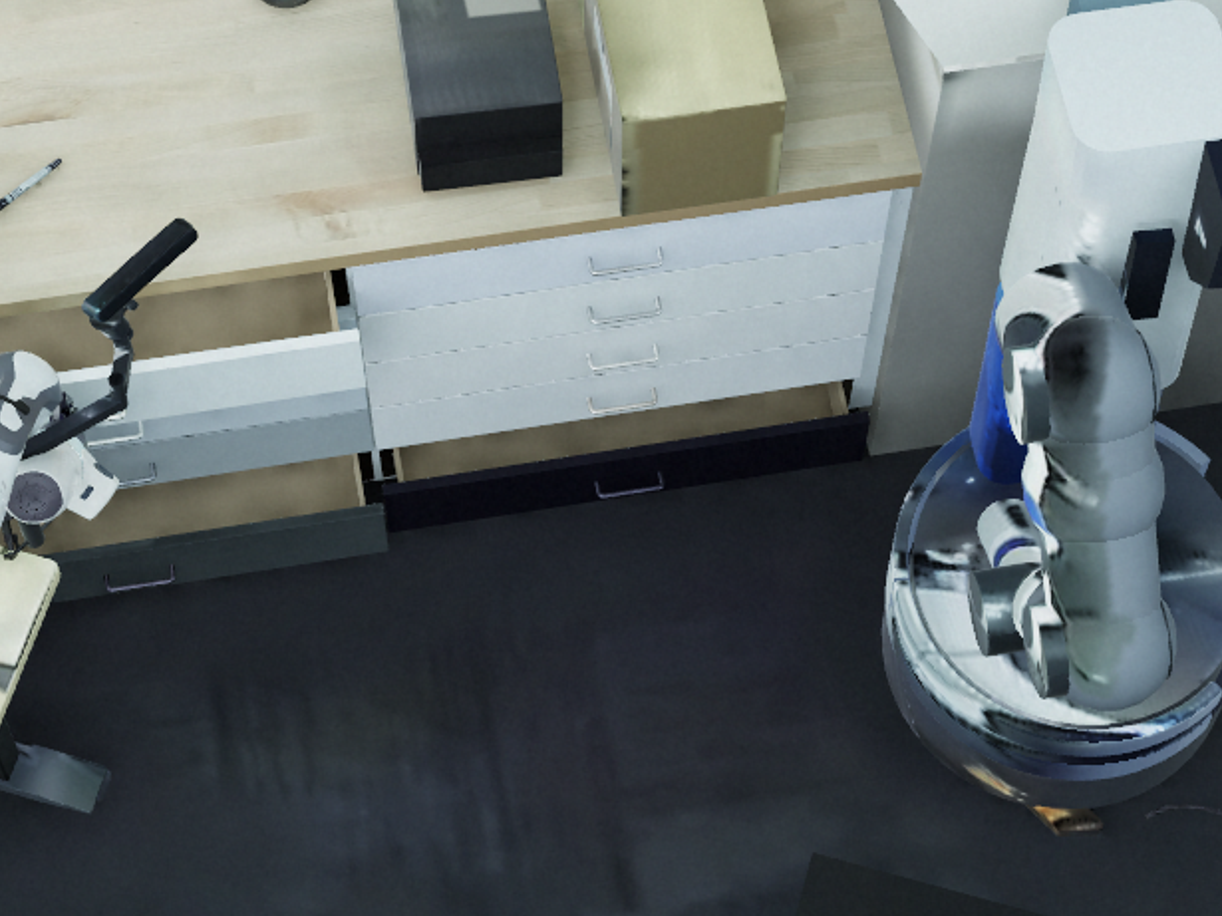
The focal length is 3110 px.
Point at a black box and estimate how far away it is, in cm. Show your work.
Pixel: (456, 0)
Endpoints: (401, 64), (552, 43)
Apparent size = √((552 - 401)² + (64 - 43)²) = 152 px
True size ≈ 20.6 cm
Depth = focal length × true size / apparent size = 3110 × 20.6 / 152 = 421.5 cm
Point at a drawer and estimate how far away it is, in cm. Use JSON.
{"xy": [694, 291], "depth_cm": 451.6}
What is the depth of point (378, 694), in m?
4.882
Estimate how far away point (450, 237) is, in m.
4.253
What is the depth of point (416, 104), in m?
4.168
